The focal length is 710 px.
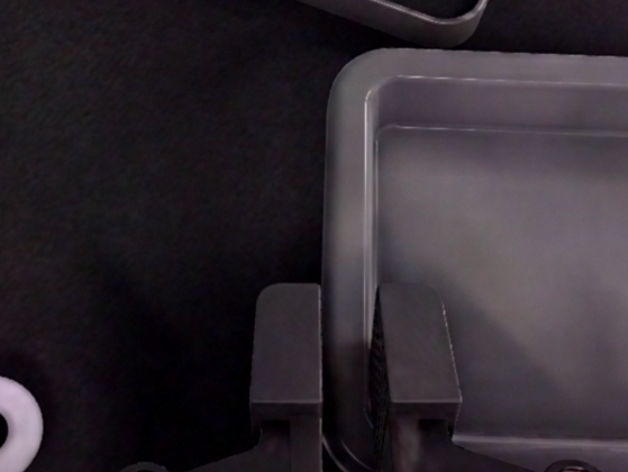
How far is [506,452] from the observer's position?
93mm

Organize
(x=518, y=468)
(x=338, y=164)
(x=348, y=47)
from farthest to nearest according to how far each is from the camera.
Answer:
(x=348, y=47) → (x=338, y=164) → (x=518, y=468)

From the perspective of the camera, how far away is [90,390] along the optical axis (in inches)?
5.08

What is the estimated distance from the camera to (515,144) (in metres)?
0.121

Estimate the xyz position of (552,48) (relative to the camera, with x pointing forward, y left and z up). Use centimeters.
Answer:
(15.6, -5.2, 4.1)

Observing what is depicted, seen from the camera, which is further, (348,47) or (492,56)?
(348,47)

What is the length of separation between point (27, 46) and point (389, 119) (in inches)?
3.38

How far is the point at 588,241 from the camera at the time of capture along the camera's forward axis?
0.381ft

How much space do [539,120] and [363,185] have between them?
1.43 inches

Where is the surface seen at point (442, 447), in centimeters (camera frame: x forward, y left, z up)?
(7.6, -1.4, -2.3)

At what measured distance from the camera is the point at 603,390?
0.108 metres

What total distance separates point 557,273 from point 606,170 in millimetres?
21

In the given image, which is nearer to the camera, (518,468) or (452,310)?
(518,468)

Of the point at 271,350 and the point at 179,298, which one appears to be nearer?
the point at 271,350

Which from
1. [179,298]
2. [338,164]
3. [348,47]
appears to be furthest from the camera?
[348,47]

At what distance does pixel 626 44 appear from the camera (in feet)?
0.517

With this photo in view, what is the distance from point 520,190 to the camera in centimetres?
11.9

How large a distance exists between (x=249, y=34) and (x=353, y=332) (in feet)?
0.279

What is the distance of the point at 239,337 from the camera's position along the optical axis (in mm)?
133

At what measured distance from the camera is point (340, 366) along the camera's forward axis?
9.6 cm

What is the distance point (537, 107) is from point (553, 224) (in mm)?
19

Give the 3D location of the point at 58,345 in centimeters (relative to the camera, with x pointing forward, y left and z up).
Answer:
(13.2, 4.8, -2.0)

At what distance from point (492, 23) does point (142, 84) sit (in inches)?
3.10
